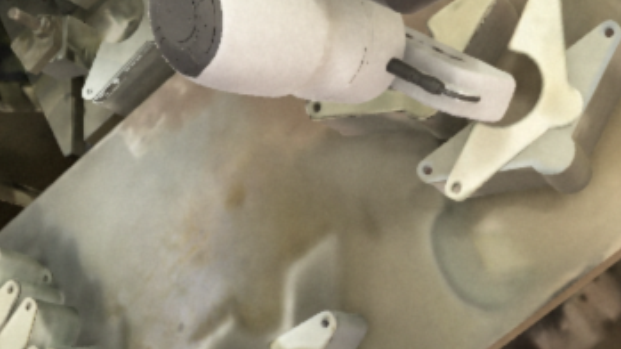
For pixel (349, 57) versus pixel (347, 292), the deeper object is pixel (347, 292).
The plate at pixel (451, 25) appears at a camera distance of 0.80 meters.
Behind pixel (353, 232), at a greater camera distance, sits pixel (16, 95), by 0.30 meters.
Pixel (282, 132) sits 0.95 meters from the camera.
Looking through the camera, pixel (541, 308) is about 0.78 meters away.
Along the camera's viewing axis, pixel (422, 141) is 0.87 meters out.
